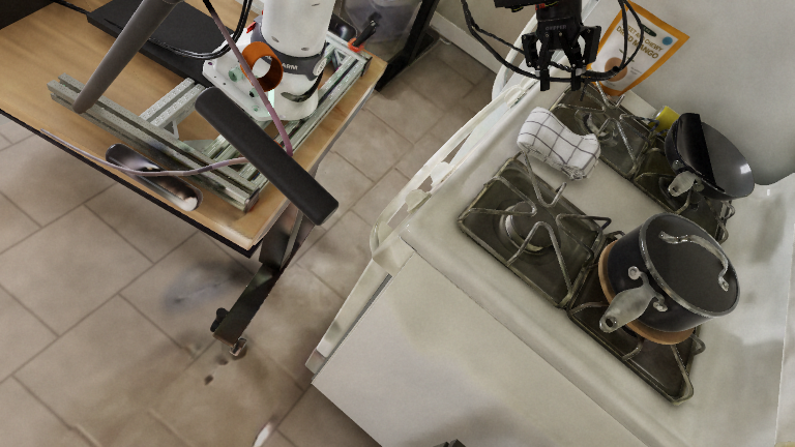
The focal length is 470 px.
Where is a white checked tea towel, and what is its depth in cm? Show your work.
Pixel: (536, 133)
Opposite edges: (522, 124), (596, 164)
Span in pixels = √((596 − 522)² + (164 − 124)²) = 84 px
True span ≈ 15.4 cm
Distance = focal length × true span ÷ span in pixels = 470 × 15.4 ÷ 84 = 86.2 cm
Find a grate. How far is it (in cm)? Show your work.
Pixel: (484, 188)
Opposite edges: (484, 183), (586, 266)
Span in pixels = √((586 − 484)² + (266 − 183)²) = 132 px
True span ≈ 22.0 cm
Distance = focal length × true span ÷ span in pixels = 470 × 22.0 ÷ 132 = 78.3 cm
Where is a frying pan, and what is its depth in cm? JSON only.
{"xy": [727, 155], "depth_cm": 103.0}
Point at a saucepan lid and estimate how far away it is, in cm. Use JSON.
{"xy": [694, 280], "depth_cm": 65.9}
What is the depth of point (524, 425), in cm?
85.2
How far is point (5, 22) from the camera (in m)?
0.857
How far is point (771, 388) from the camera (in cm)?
69.8
